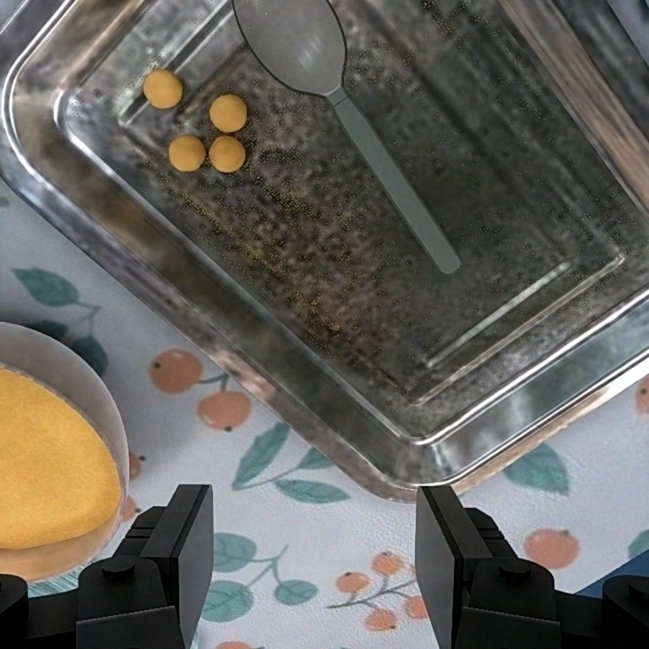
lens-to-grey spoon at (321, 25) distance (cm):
23.2
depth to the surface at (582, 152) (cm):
25.7
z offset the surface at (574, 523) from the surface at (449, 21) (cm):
11.5
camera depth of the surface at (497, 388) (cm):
31.0
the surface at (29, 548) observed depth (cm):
30.2
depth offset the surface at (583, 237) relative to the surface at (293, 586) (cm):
-10.3
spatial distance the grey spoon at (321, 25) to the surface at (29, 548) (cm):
24.3
